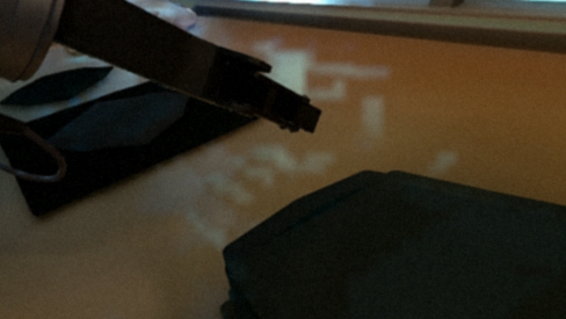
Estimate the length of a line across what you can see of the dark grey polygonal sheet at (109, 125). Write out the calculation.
Physical span ≈ 18.5 cm
Opposite edges: (51, 135), (184, 113)
Span in the image = √((184 - 51)² + (135 - 113)²) = 135 px
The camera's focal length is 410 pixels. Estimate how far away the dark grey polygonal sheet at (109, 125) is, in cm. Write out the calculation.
Distance from the camera = focal length × physical span / span in the image = 410 × 18.5 / 135 = 56.2 cm
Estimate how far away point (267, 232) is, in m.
0.259
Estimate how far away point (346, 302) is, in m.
0.189
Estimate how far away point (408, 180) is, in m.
0.265
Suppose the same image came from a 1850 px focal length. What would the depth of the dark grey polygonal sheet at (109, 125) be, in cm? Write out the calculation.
Distance from the camera = focal length × physical span / span in the image = 1850 × 18.5 / 135 = 253.5 cm
